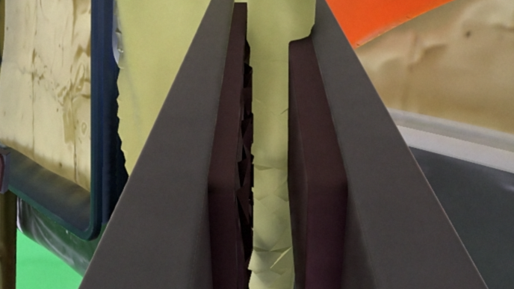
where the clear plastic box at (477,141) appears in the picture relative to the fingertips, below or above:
below
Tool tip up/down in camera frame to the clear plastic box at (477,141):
down
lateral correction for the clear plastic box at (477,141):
7.2cm right
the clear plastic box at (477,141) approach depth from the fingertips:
8.1cm
